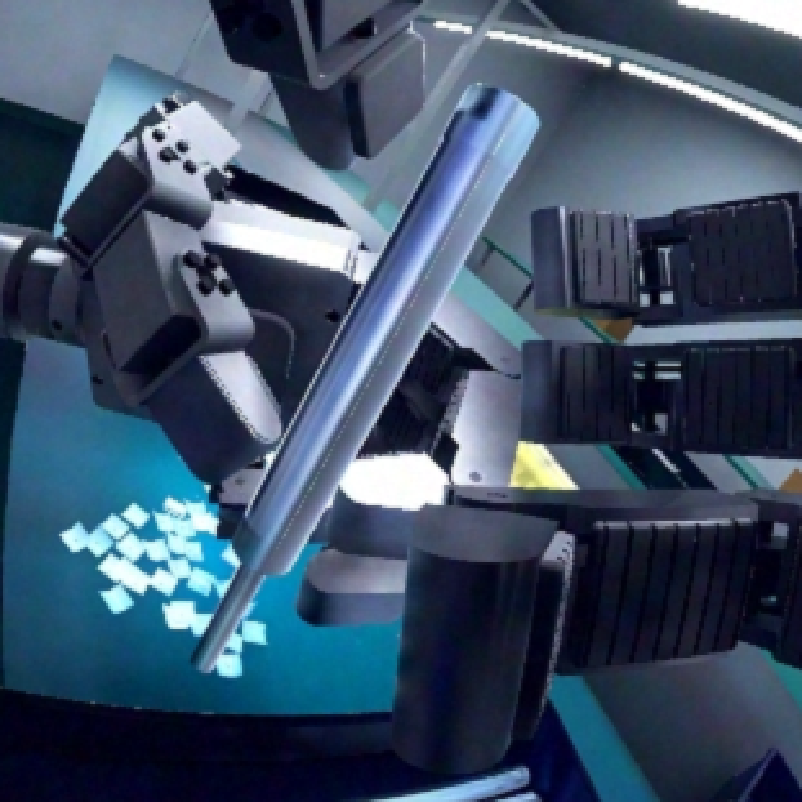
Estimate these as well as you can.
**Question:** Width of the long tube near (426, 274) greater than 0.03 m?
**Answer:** No.

